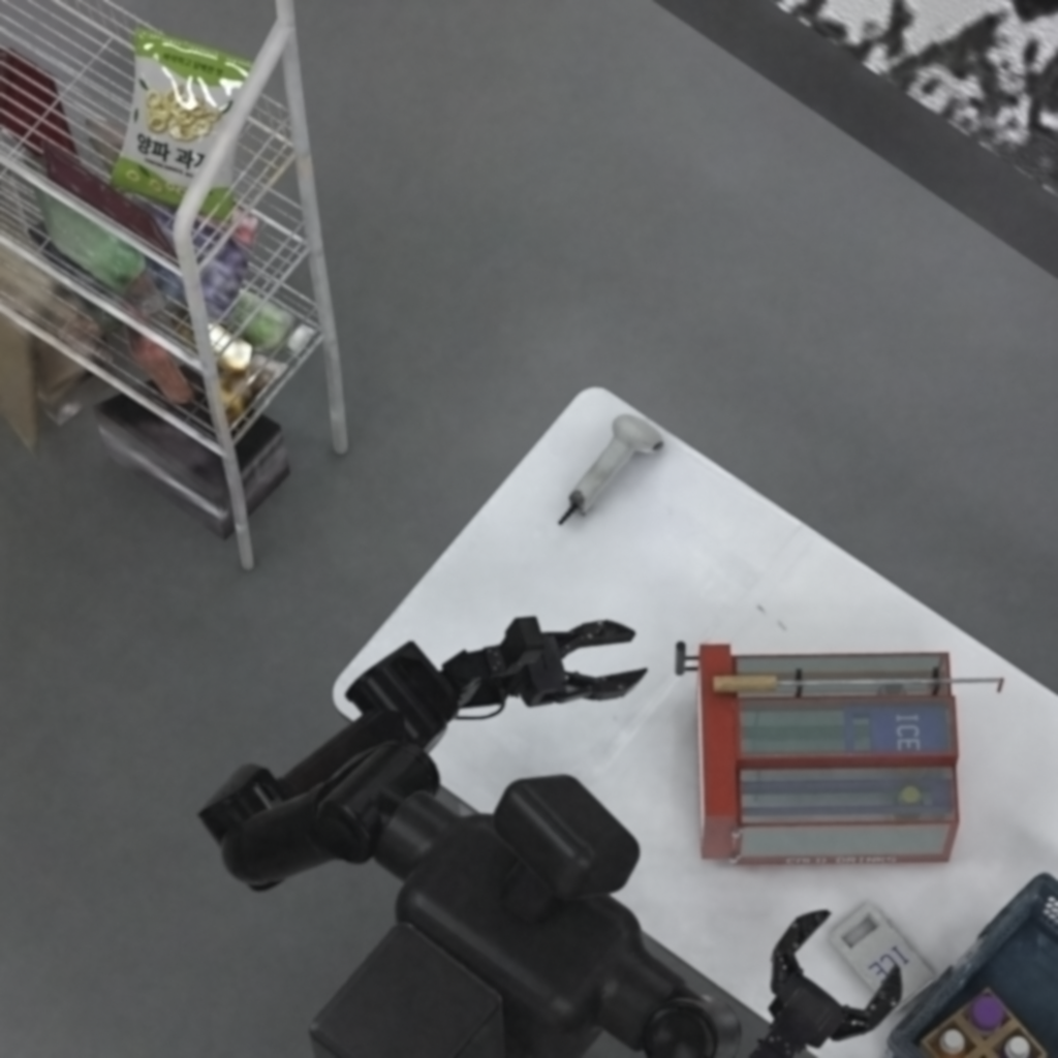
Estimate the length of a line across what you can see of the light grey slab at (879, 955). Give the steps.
True size ≈ 13.2 cm
Endpoints: (847, 919), (915, 995)
Size in the image = sqrt((915 - 847)^2 + (995 - 919)^2) = 102 px
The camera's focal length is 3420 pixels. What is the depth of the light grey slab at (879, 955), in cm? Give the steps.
Distance = focal length * true size / size in the image = 3420 * 13.2 / 102 = 442.6 cm
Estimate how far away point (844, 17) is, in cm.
592.7
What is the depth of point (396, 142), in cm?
584.4
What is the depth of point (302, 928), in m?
5.281
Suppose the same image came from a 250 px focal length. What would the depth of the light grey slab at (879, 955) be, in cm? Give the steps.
Distance = focal length * true size / size in the image = 250 * 13.2 / 102 = 32.4 cm
